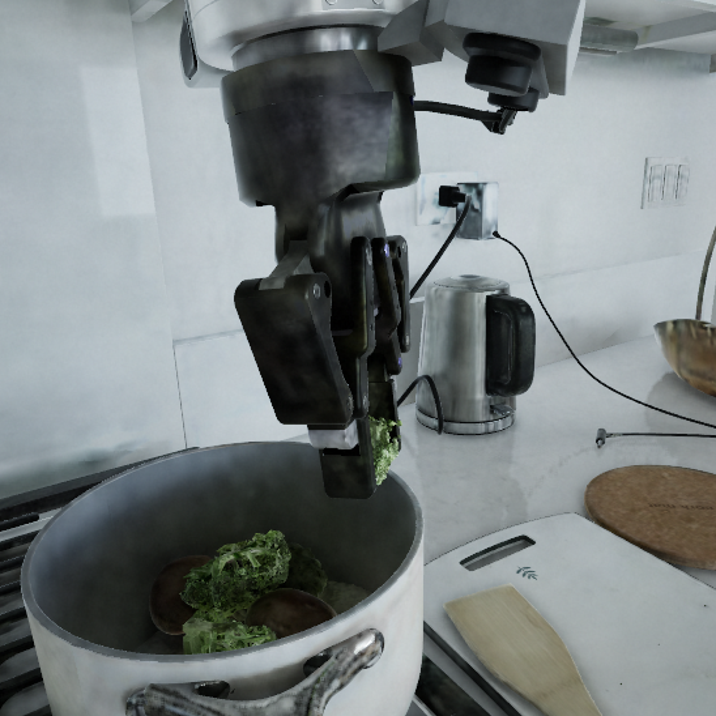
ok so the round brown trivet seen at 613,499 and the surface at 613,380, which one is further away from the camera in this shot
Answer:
the surface at 613,380
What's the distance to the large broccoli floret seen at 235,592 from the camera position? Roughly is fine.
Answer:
35 cm
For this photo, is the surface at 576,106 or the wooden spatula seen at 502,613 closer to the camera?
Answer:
the wooden spatula seen at 502,613
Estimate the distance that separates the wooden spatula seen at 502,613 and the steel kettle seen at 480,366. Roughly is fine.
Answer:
38 cm
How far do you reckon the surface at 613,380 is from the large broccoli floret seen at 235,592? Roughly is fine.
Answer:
81 cm
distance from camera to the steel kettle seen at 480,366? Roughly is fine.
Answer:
79 cm
